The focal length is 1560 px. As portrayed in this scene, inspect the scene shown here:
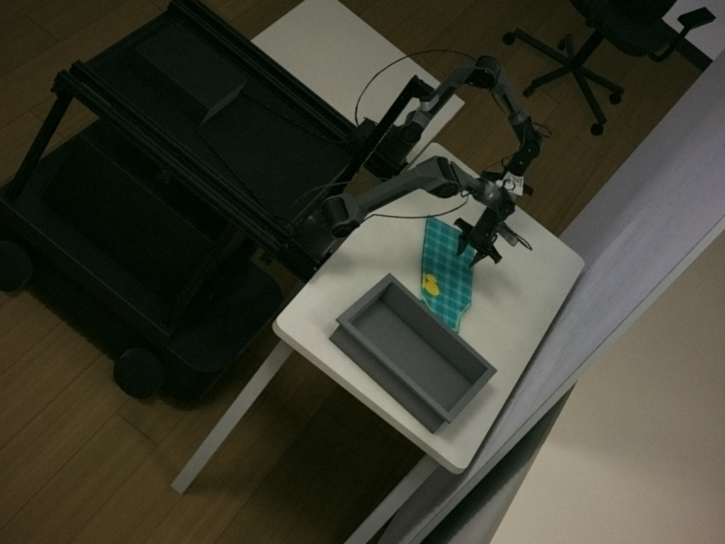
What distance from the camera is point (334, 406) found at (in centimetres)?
490.2

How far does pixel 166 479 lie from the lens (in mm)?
4346

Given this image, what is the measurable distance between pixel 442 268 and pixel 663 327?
2.087 feet

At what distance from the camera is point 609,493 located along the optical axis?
145.89 inches

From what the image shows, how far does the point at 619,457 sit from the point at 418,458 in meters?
1.218

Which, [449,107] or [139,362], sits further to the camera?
[449,107]

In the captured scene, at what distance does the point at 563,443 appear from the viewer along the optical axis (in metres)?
3.742

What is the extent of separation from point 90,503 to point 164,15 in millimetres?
1409

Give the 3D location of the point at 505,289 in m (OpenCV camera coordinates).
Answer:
(0.408, 0.050, 4.451)

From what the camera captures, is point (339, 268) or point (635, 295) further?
point (339, 268)

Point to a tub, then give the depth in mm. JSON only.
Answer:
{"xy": [415, 371], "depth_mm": 3993}

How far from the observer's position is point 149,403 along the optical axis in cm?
450.2

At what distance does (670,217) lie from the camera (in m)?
3.963

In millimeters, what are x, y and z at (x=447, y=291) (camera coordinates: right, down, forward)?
(233, 54, 4283)

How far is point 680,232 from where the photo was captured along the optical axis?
3617mm

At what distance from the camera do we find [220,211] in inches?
158.19

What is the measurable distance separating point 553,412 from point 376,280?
1.958 ft

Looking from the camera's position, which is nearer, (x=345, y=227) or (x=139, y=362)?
(x=345, y=227)
